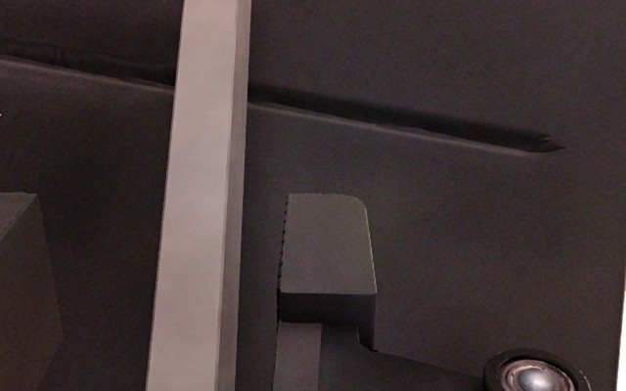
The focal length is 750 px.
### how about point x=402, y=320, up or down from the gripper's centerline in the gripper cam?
I'd say down.

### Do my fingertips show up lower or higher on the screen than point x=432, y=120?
In the shot, the fingertips appear lower than point x=432, y=120.

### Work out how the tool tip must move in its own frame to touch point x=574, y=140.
The gripper should go 8.6 centimetres right, 3.3 centimetres down and 12.1 centimetres forward.

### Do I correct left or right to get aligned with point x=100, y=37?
Should be left.

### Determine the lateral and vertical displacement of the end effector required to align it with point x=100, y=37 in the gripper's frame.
It's 4.6 centimetres left and 1.2 centimetres down.

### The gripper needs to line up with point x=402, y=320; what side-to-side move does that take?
3.7 centimetres right, roughly.

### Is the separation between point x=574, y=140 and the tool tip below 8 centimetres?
No.

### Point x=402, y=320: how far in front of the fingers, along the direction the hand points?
8.3 centimetres or so.

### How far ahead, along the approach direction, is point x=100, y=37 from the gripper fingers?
Around 14.9 centimetres to go.

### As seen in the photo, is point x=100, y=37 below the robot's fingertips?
No.

